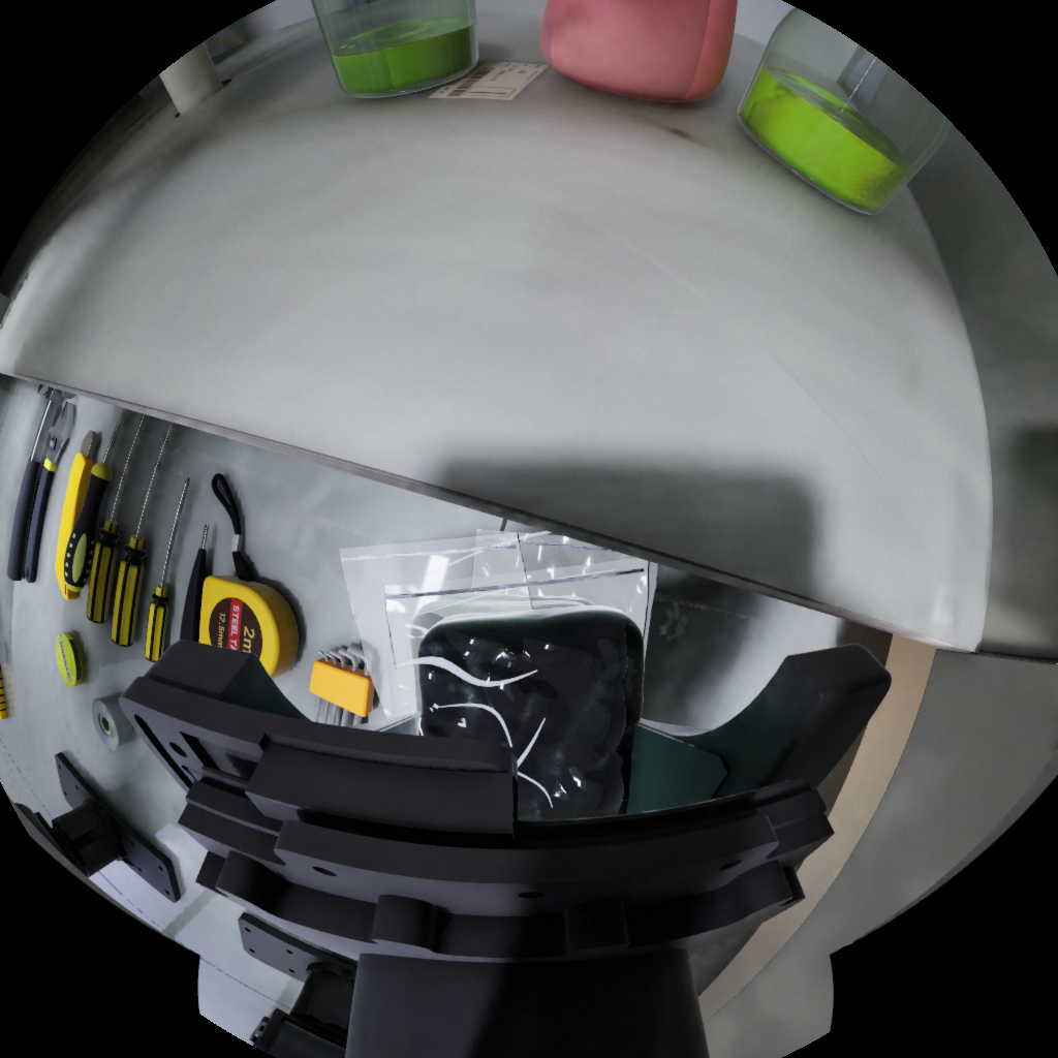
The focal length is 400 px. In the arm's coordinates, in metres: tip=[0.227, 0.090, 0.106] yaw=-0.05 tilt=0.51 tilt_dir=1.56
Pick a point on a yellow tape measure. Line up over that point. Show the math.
Yellow tape measure: pixel (251, 622)
Spot straight below the gripper: (517, 709)
Offset right in the image ≈ -0.137 m
Offset up in the image ≈ 0.029 m
Image right, in the arm's axes = (cos(yaw), sin(yaw)) = (cos(-0.05), sin(-0.05)) = (0.999, -0.050)
Image up, in the arm's axes = (-sin(yaw), cos(yaw)) = (0.050, 0.999)
Move = offset right * image right + offset up * image up = -0.137 * (0.999, -0.050) + 0.029 * (0.050, 0.999) = (-0.135, 0.036) m
New position = tip + move = (0.227, 0.090) + (-0.135, 0.036) = (0.092, 0.126) m
Distance to move = sqrt((-0.135)^2 + 0.036^2) = 0.140 m
Lined up before the move (within 0.02 m)? 0.140 >= 0.02, so no
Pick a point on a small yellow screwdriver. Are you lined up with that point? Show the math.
Small yellow screwdriver: pixel (155, 611)
Spot straight below the gripper: (517, 709)
Offset right in the image ≈ -0.235 m
Offset up in the image ≈ 0.024 m
Image right, in the arm's axes = (cos(yaw), sin(yaw)) = (cos(-0.05), sin(-0.05)) = (0.999, -0.050)
Image up, in the arm's axes = (-sin(yaw), cos(yaw)) = (0.050, 0.999)
Move = offset right * image right + offset up * image up = -0.235 * (0.999, -0.050) + 0.024 * (0.050, 0.999) = (-0.234, 0.036) m
New position = tip + move = (0.227, 0.090) + (-0.234, 0.036) = (-0.007, 0.126) m
Distance to move = sqrt((-0.234)^2 + 0.036^2) = 0.237 m
Lined up (within 0.02 m)? 0.237 >= 0.02, so no
